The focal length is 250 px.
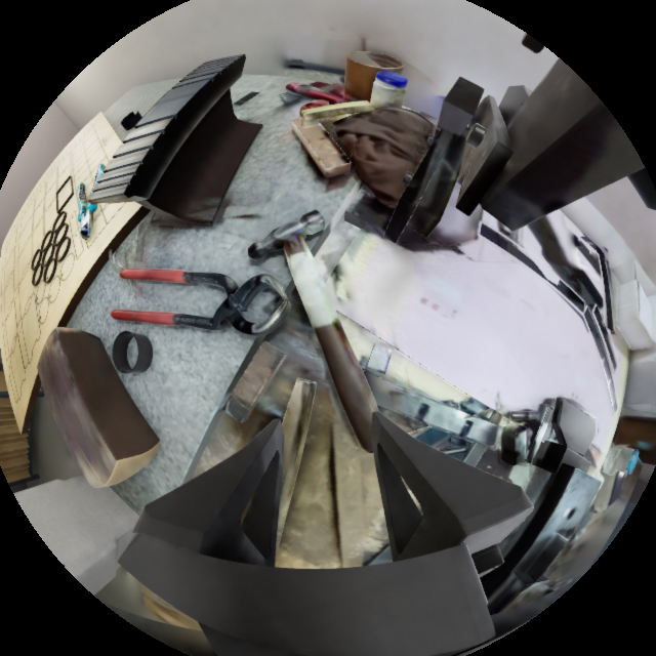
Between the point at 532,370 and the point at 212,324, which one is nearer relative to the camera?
the point at 212,324

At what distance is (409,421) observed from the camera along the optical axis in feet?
0.735

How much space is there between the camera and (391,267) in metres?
0.241

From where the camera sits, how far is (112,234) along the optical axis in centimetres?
20.9

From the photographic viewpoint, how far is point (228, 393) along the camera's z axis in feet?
0.687

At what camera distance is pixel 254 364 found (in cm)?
20.1

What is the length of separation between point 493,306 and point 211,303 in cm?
30.0

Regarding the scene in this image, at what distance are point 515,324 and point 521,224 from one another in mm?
212

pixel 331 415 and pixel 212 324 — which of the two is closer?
pixel 212 324

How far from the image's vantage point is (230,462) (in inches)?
2.45

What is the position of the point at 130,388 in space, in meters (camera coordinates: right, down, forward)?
(-0.216, 0.067, 0.201)

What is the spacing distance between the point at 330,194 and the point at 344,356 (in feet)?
0.554

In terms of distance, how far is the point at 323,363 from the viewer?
9.14 inches

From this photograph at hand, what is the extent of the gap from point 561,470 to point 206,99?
1.847 ft

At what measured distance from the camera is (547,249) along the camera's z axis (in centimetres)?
24.0

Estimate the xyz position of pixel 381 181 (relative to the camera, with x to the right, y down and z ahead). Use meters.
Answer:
(0.057, -0.155, 0.224)
